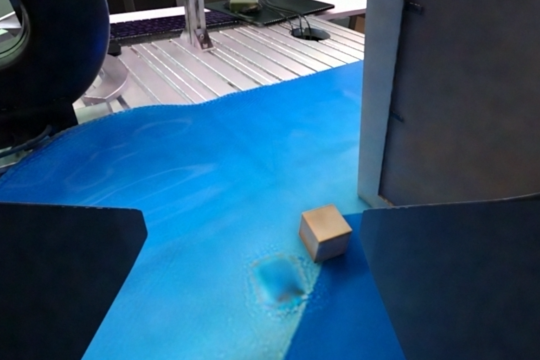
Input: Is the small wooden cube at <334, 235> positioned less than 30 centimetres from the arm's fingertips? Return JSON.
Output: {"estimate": true}
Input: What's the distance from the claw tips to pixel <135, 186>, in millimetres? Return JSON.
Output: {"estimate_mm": 229}
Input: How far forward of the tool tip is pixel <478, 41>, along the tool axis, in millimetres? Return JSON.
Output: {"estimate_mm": 63}
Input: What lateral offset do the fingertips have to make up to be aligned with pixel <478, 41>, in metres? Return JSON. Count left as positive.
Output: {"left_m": -0.099}
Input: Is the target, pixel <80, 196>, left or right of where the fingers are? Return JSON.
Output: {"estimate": "left"}
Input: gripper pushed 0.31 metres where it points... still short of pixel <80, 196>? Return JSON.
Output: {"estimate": false}
